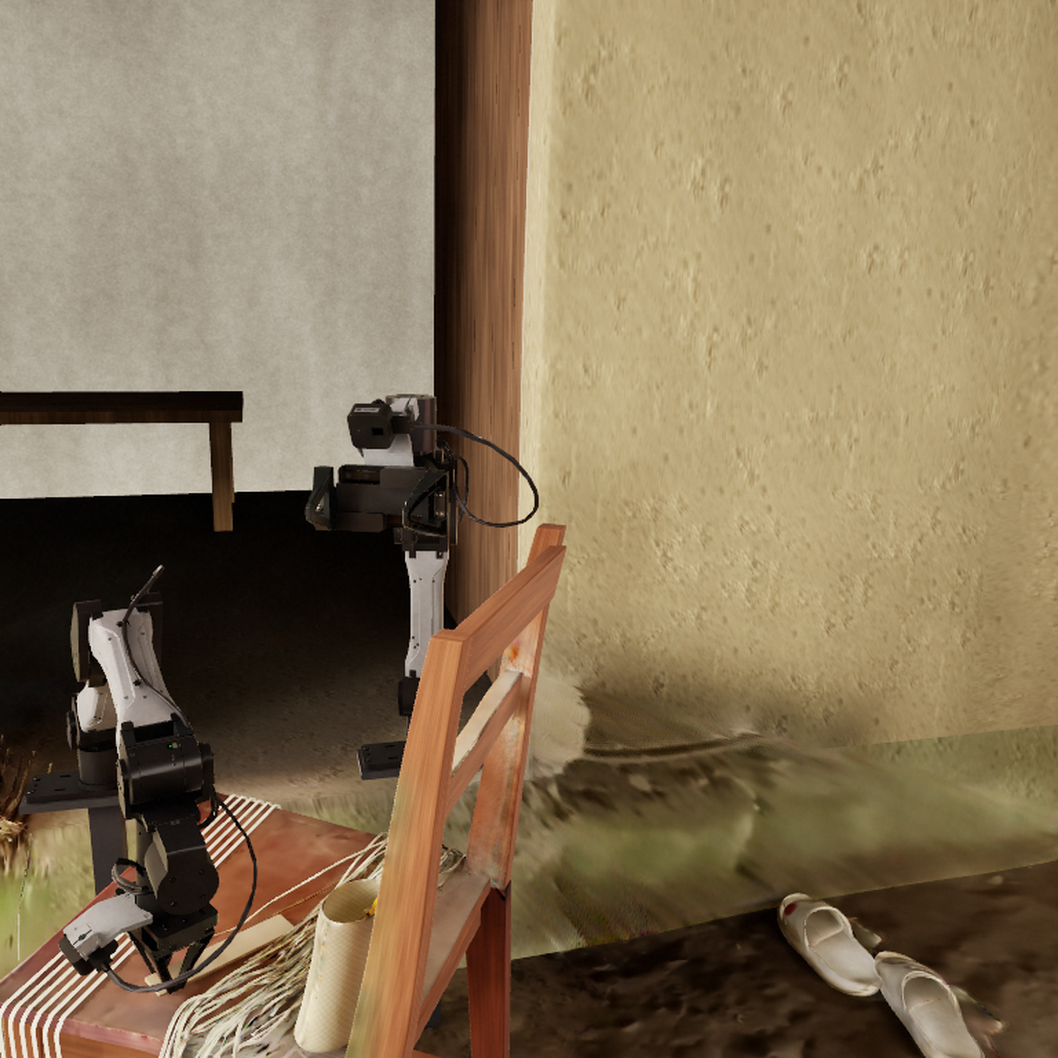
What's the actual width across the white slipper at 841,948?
Around 0.11 metres.
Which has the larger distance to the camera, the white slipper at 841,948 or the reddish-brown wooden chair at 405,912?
The white slipper.
